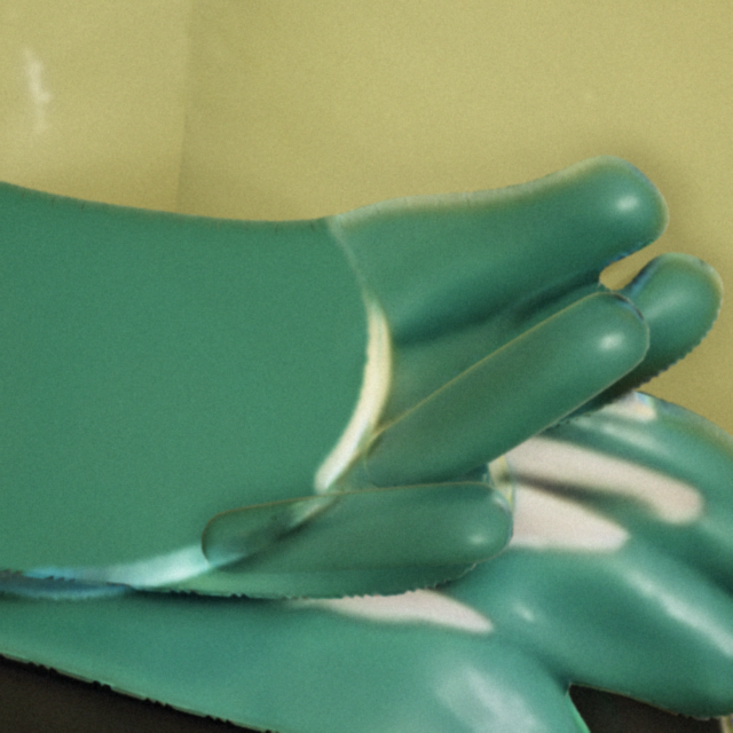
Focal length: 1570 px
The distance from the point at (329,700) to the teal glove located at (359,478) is 42 millimetres.
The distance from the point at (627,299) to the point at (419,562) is 64 millimetres.
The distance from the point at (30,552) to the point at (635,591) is 113 millimetres.
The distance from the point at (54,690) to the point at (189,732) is 26 millimetres.
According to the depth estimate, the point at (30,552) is 287 millimetres from the camera.
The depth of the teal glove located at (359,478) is 297 millimetres.
